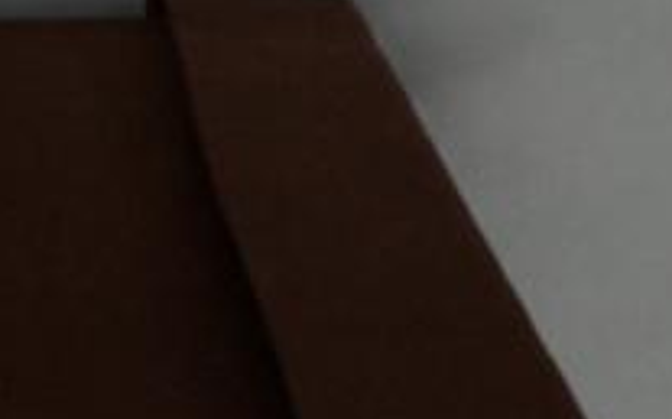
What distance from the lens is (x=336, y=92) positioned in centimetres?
38.7

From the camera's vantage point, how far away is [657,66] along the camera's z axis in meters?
0.514

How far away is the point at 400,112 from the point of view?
1.261ft

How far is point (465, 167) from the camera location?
1.686 feet

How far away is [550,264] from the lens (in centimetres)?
54.7

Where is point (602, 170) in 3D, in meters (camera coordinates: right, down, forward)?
(0.091, -0.013, 0.531)

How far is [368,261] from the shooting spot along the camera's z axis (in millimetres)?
319

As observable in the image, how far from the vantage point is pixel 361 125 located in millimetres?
375

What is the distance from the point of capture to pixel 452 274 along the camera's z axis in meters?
0.320

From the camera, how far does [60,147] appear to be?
36.8cm
